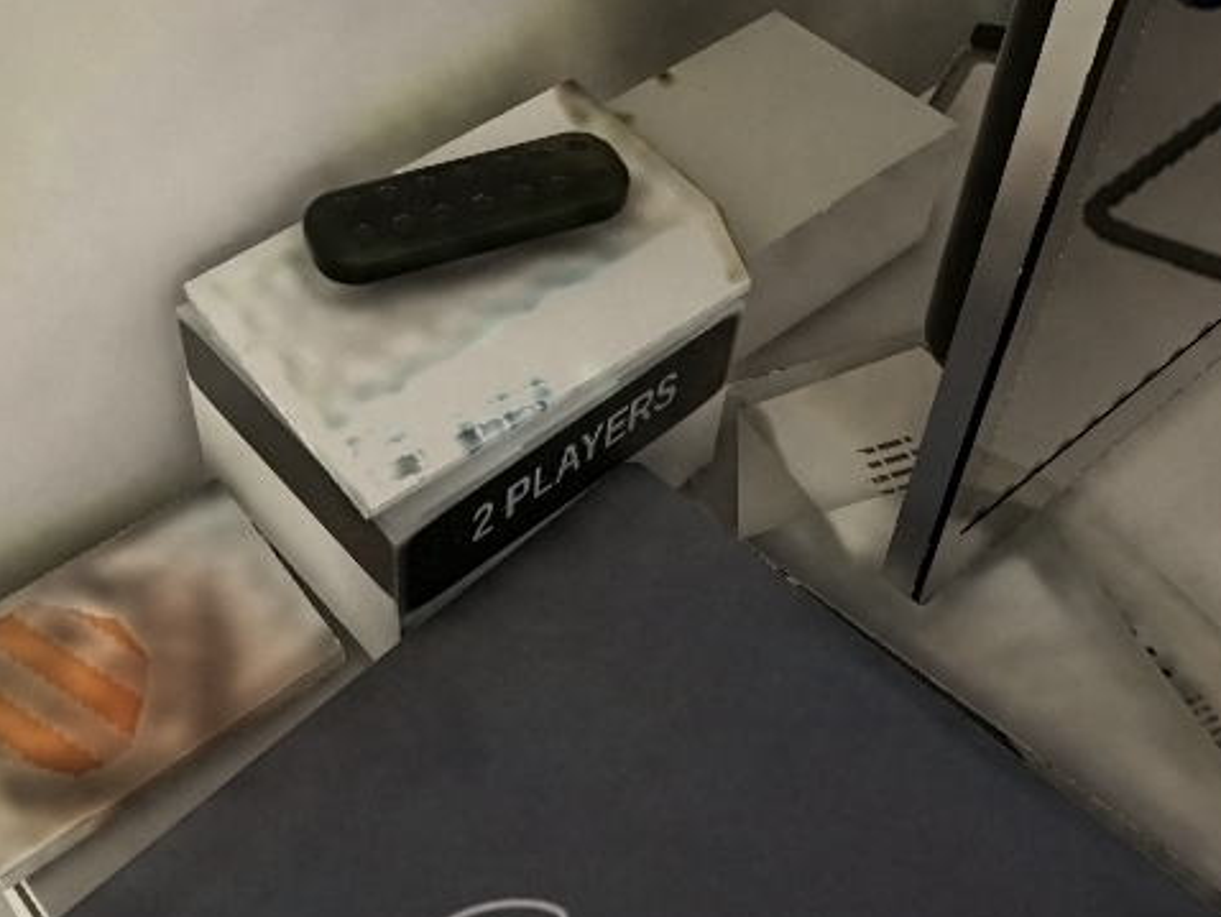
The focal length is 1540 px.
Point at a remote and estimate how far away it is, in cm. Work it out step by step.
Position in the image: (581, 164)
Edge pixels: (306, 247), (627, 167)
Size in the image = sqrt((627 - 306)**2 + (247 - 167)**2) = 331 px
Physical size ~ 11.4 cm
Depth = focal length * physical size / size in the image = 1540 * 11.4 / 331 = 53.0 cm
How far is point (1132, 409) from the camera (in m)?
0.527
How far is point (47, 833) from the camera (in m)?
0.480
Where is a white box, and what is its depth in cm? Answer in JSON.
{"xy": [690, 412], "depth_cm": 54.0}
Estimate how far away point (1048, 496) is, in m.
0.521
